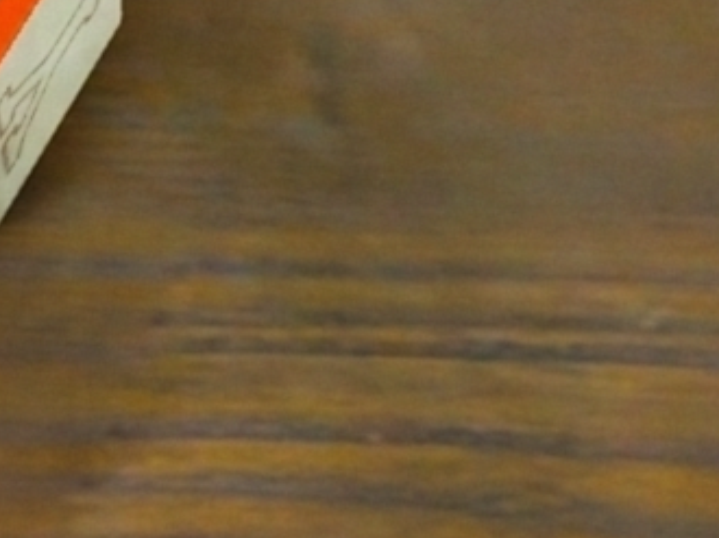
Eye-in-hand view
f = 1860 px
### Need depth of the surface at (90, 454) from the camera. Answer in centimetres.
That's 18.0cm.

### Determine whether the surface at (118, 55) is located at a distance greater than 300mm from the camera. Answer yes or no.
no

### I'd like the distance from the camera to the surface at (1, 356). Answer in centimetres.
Roughly 18.2cm from the viewpoint.

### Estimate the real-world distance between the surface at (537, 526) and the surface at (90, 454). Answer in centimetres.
About 4.4cm.

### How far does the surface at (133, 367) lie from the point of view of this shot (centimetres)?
Looks like 18.3cm.

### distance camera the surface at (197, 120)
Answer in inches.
Close to 7.6in.

